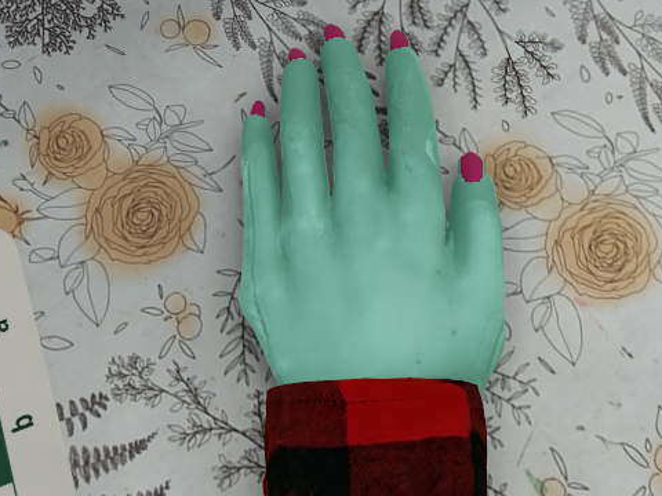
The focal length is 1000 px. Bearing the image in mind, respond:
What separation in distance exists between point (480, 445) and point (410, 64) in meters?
0.14

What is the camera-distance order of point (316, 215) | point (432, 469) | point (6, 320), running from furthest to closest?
point (6, 320) → point (316, 215) → point (432, 469)

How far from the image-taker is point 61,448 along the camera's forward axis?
0.36 m

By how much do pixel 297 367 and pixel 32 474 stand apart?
0.351 ft

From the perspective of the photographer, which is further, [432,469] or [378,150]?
[378,150]

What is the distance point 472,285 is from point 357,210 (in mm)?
46

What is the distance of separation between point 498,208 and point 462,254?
1.10 inches

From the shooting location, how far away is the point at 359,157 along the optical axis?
13.58 inches

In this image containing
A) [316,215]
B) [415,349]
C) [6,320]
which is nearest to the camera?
[415,349]

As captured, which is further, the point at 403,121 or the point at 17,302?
the point at 17,302

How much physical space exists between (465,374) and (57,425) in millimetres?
149

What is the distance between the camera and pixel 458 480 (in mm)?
295

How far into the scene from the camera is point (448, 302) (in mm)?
330

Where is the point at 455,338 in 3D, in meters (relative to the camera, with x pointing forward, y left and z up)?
(0.324, -0.041, -0.029)

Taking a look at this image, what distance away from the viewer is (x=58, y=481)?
1.168 feet

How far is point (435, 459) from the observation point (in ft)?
0.98

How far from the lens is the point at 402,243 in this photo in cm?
33.3

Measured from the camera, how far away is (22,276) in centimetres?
37.9

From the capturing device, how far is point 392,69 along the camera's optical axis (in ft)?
1.22

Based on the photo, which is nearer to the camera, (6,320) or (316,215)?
(316,215)

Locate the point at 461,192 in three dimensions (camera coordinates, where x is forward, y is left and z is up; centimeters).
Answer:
(35.8, -4.7, 2.0)

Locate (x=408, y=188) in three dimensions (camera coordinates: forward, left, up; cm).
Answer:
(33.9, -2.6, 2.0)

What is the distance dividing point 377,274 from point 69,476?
0.432ft
